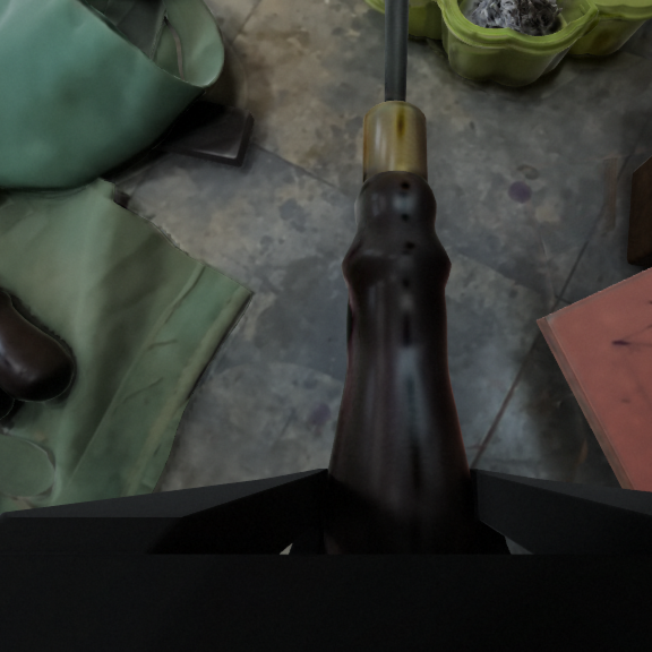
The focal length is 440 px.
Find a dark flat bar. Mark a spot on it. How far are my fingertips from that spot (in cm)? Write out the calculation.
Where the fingertips would meet: at (397, 494), depth ≈ 11.0 cm
Dark flat bar: at (216, 129), depth ≈ 32.8 cm
Ahead = object depth - fingertip depth = 32.8 - 11.0 = 21.8 cm
Right of the fingertips ≈ -12.8 cm
Down from the fingertips ≈ -18.8 cm
Distance = √(ahead² + right² + down²) = √(21.8² + (-12.8)² + (-18.8)²) = 31.5 cm
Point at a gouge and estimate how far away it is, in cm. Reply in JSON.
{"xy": [408, 442], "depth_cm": 9.1}
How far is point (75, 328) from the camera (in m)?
0.31
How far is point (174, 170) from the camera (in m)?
0.34
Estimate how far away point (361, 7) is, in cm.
35.5
